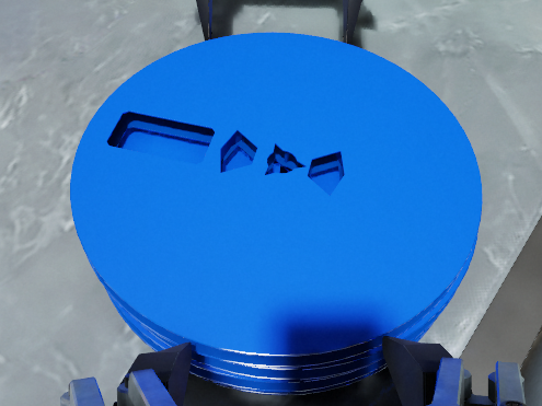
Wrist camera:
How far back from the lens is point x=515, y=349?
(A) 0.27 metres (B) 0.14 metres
A
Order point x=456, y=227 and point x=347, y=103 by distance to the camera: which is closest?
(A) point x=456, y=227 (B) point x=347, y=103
A
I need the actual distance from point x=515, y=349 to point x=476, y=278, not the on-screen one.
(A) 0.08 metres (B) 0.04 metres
B
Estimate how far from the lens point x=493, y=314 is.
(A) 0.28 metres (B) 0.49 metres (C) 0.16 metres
A
